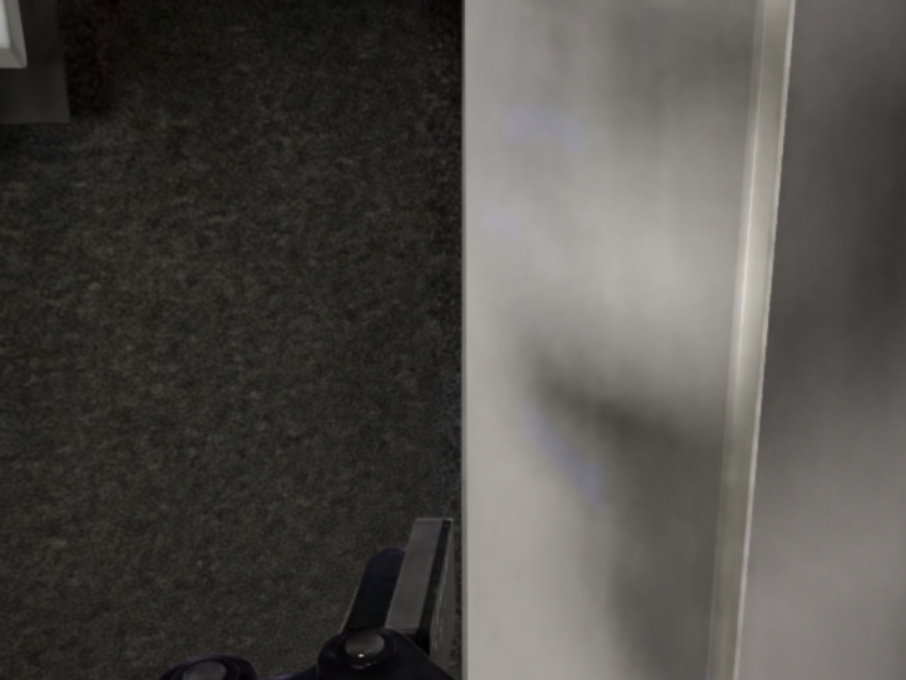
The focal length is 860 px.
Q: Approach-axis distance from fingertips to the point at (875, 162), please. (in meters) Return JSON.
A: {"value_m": 0.212}
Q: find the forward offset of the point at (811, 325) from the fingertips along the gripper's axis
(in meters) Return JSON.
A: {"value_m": 0.201}
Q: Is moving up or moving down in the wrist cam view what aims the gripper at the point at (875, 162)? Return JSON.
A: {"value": "up"}
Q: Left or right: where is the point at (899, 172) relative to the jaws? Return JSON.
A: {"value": "right"}
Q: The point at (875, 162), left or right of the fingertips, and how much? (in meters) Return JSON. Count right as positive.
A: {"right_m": 0.114}
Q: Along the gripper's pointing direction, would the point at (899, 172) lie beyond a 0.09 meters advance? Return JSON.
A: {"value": true}
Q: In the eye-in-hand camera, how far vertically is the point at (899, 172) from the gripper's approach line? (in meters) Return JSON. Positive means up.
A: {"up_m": 0.059}
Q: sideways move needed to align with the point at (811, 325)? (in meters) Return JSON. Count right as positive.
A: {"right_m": 0.090}
